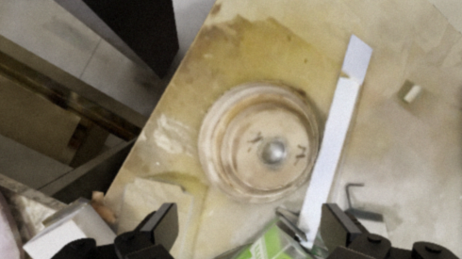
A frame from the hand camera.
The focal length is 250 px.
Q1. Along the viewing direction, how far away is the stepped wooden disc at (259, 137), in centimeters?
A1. About 16.9 centimeters.

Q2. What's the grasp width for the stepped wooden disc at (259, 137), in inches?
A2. About 3.8 inches.

